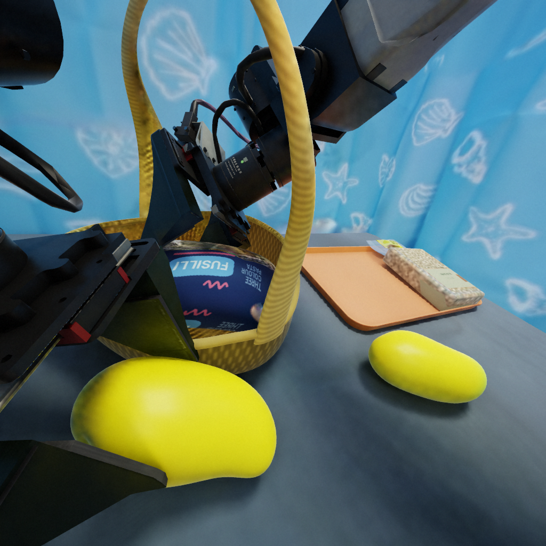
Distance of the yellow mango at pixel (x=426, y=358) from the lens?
21.0 centimetres
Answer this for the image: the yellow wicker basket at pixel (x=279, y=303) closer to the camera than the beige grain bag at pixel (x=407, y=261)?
yes
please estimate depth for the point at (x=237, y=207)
26.8 centimetres
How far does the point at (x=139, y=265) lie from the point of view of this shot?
10.5 centimetres
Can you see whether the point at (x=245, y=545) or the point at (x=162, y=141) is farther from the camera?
the point at (x=162, y=141)
